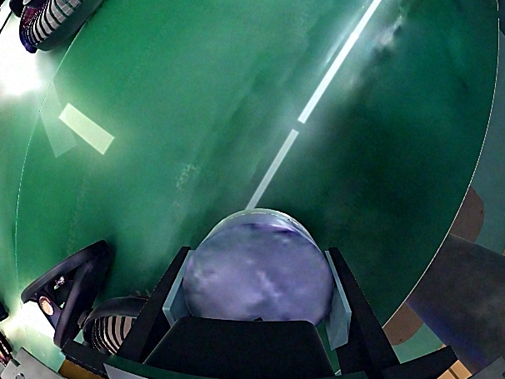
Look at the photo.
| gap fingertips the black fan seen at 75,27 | 29 centimeters |
